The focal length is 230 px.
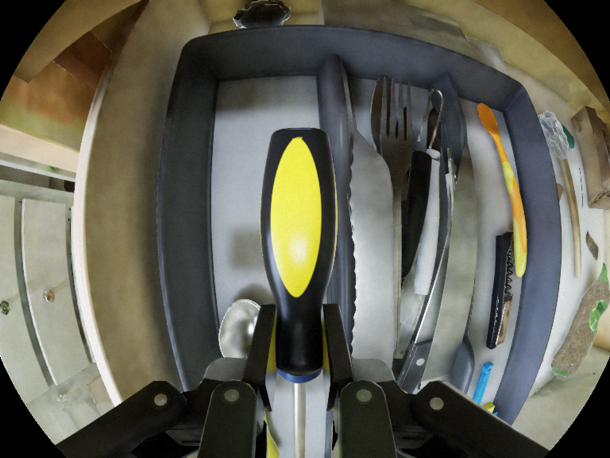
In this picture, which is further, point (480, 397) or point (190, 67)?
point (480, 397)

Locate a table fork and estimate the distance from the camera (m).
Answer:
[391,152], 0.144 m

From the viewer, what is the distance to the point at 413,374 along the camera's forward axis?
0.468ft

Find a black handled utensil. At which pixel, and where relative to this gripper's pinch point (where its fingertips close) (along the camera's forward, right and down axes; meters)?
[418,209], offset (0.058, 0.083, -0.053)

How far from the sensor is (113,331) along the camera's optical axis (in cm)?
8.1

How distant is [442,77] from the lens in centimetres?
14.7

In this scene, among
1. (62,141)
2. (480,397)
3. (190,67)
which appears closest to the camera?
(62,141)

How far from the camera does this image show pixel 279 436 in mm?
157

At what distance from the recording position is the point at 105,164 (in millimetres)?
82

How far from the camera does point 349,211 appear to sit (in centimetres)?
15.3

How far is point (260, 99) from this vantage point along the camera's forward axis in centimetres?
16.0

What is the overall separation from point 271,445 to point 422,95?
346 mm

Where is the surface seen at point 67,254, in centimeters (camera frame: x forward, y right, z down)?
(36.9, -63.3, 6.7)

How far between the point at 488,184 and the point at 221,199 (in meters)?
0.23

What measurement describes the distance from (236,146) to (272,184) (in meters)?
0.11

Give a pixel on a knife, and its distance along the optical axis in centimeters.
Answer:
[376, 228], 12.7 centimeters

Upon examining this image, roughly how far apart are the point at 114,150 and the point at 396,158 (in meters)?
0.18

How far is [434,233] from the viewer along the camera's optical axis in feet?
0.49

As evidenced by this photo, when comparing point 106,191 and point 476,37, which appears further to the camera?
point 476,37

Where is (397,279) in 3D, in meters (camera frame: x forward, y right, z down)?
(0.146, 0.064, 0.035)
